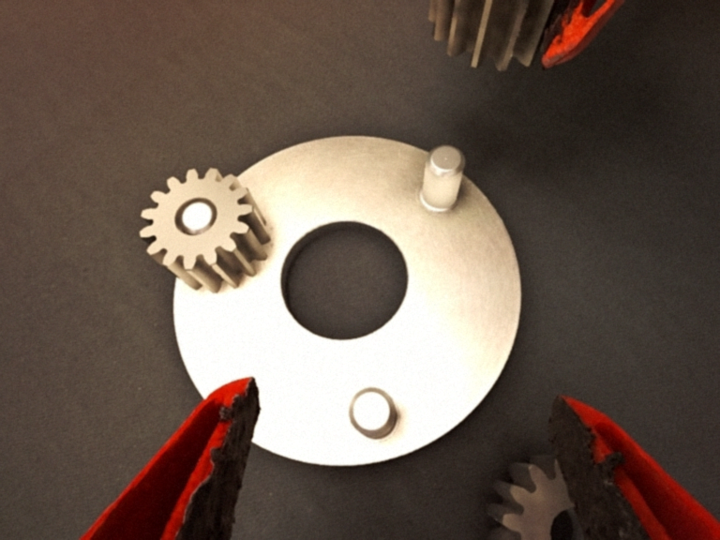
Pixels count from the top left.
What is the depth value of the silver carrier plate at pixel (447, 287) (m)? 0.172 metres
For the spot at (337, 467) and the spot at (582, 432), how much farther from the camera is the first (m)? 0.078 metres
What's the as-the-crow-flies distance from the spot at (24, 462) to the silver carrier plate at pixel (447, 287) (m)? 0.172 metres
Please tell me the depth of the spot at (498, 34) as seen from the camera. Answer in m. 0.128 metres
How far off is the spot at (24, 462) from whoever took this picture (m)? 0.166 metres
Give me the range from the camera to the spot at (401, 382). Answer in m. 0.160 metres
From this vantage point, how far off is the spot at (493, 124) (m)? 0.208 metres
